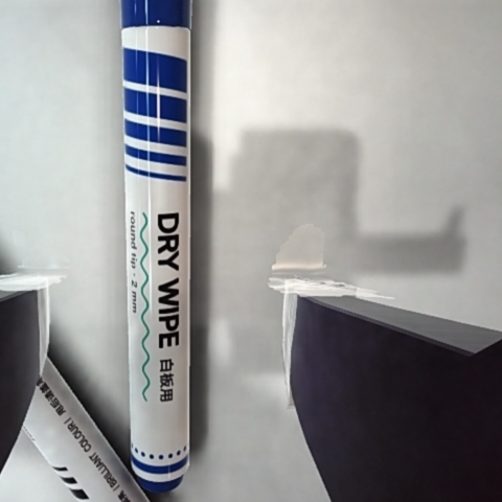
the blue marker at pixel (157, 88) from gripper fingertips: 0.04m
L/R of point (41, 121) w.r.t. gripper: left
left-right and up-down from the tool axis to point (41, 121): left 0.03m, up 0.03m
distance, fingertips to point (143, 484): 0.06m
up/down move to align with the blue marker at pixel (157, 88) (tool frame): up 0.04m
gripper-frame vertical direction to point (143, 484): down
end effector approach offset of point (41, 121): 0.04m
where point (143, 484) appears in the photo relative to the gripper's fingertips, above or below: below
